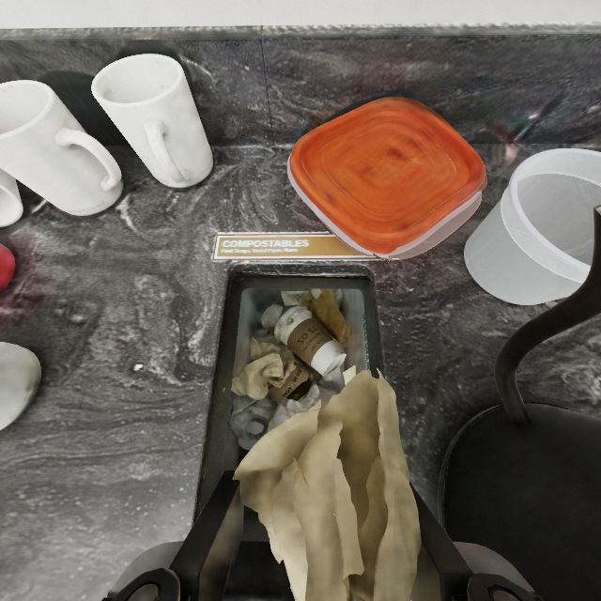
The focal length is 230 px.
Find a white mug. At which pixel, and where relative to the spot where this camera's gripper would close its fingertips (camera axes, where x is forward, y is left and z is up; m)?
(153,121), offset (0.119, 0.134, 0.230)

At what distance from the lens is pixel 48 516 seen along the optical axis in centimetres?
16.5

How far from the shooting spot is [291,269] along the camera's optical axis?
235 mm

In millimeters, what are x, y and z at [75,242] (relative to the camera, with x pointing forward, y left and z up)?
(251, 243, 62)

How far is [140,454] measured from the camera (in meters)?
0.178

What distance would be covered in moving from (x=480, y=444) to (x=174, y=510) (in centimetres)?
21.2

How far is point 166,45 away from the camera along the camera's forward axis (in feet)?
0.708

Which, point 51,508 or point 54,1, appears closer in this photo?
point 51,508

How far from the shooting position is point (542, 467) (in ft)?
0.382

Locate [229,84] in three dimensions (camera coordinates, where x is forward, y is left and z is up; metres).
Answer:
(0.242, 0.074, 0.226)

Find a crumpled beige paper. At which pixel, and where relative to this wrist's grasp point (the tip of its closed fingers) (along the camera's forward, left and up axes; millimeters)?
(307, 505), offset (-26, 3, 19)

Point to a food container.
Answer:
(444, 224)

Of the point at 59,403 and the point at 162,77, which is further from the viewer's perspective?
the point at 162,77

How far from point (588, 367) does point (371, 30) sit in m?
0.352

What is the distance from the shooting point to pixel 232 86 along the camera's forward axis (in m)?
0.244

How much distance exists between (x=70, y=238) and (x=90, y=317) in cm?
10.4

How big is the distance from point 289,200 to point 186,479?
0.275 meters

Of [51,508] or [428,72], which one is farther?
[428,72]

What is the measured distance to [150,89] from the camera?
0.793ft

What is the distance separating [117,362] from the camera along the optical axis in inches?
8.01
